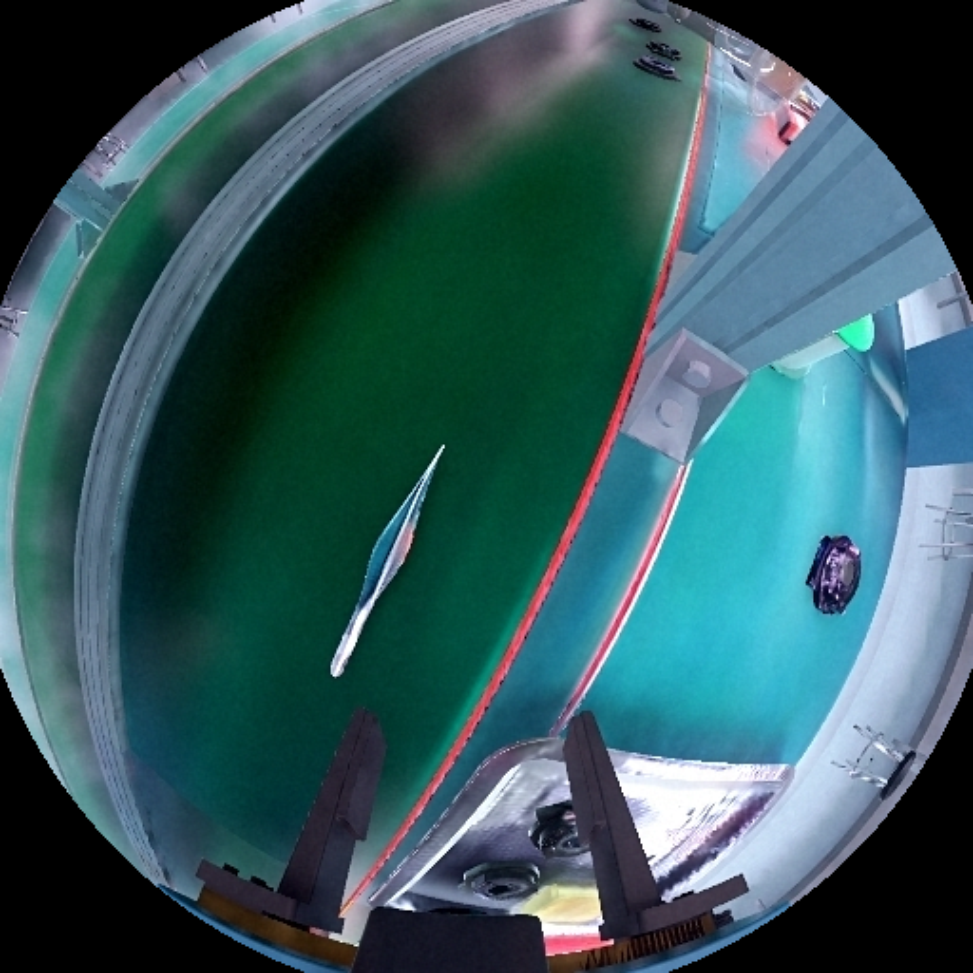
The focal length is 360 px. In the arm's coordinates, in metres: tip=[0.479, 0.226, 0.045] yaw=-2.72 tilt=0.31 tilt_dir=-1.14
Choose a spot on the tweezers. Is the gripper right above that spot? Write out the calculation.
Tweezers: pixel (394, 553)
Spot straight below the gripper: (477, 669)
Gap right in the picture ~ -0.035 m
Gap up in the picture ~ 0.056 m
Picture right, in the arm's axes = (cos(yaw), sin(yaw)) = (cos(-2.72), sin(-2.72)) = (-0.912, -0.409)
Picture up, in the arm's axes = (-sin(yaw), cos(yaw)) = (0.409, -0.912)
Move = gap right * picture right + gap up * picture up = -0.035 * (-0.912, -0.409) + 0.056 * (0.409, -0.912) = (0.055, -0.037) m
New position = tip + move = (0.479, 0.226) + (0.055, -0.037) = (0.534, 0.189) m
Distance to move = sqrt(0.055**2 + (-0.037)**2) = 0.066 m
Lined up (within 0.02 m)? 0.066 >= 0.02, so no
